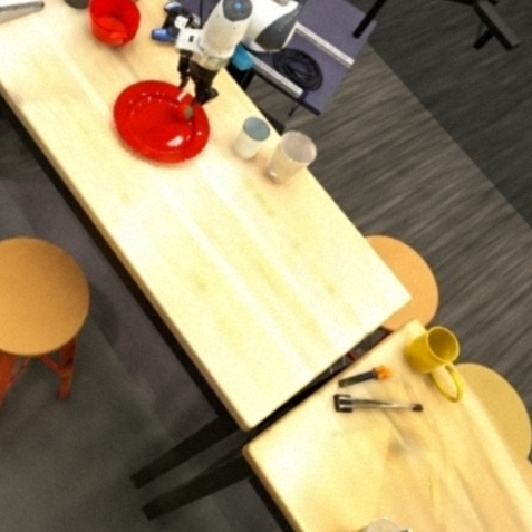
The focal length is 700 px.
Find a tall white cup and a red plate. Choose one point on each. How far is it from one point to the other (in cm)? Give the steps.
Tall white cup: at (297, 156), depth ≈ 186.2 cm
Red plate: at (144, 103), depth ≈ 185.2 cm
Difference in the image plane ≈ 42.8 cm
Depth difference = 186.2 - 185.2 = 1.0 cm
Distance = √(difference in the image plane² + depth difference²) = √(42.8² + 1.0²) = 42.8 cm
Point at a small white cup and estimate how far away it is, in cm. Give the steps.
Location: (253, 127)
Edge pixels: (235, 154), (263, 120)
Size in pixels = √((263 - 235)² + (154 - 120)²) = 44 px
Physical size ≈ 11.5 cm
Distance = focal length · physical size / size in pixels = 700 · 11.5 / 44 = 183.0 cm
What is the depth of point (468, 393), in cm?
173.7
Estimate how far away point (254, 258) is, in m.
1.734
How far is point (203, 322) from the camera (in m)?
1.612
